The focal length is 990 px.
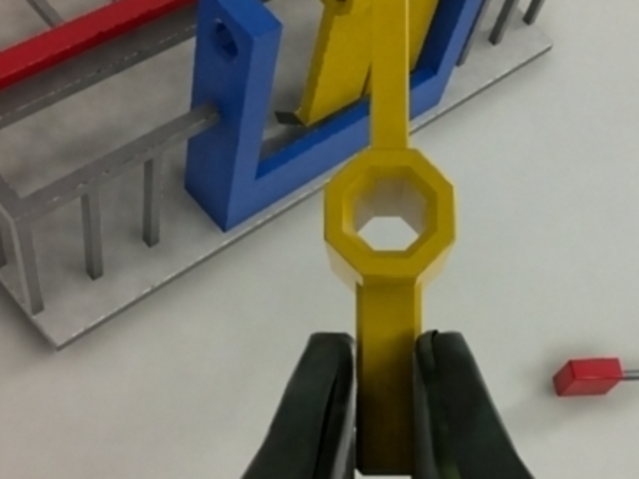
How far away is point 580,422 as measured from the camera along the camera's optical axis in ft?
1.054

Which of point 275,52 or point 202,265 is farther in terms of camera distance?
point 202,265

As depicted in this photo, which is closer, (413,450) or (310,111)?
(413,450)

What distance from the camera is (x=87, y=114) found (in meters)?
0.344

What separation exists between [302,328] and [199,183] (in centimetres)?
5.8

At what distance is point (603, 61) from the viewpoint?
0.413m

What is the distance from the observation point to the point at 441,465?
106mm

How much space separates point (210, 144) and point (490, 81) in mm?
133

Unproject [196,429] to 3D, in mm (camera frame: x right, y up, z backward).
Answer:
(-37, -58, -299)

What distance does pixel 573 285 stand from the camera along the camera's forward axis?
13.79 inches

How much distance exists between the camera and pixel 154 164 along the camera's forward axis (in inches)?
11.15

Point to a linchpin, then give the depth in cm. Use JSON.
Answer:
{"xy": [579, 381], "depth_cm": 31.3}

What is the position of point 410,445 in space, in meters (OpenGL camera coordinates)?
(0.012, -0.027, -0.130)

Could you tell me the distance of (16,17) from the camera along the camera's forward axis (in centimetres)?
36.1

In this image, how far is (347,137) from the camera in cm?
33.8

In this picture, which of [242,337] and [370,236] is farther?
[370,236]

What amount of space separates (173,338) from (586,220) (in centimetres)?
16.0
